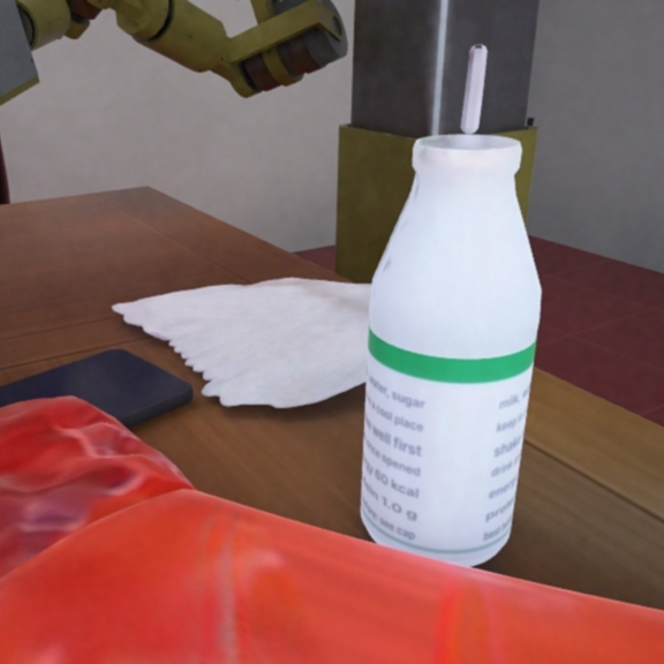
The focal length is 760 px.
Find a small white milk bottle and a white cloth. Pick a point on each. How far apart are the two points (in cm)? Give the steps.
Small white milk bottle: pixel (477, 341), depth ≈ 22.1 cm
White cloth: pixel (233, 338), depth ≈ 42.3 cm
Difference in the image plane ≈ 6.9 cm
Depth difference = 42.3 - 22.1 = 20.2 cm
Total distance = √(difference in the image plane² + depth difference²) = √(6.9² + 20.2²) = 21.3 cm
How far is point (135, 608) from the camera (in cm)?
17.6
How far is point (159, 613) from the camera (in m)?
0.174
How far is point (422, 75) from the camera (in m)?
0.655
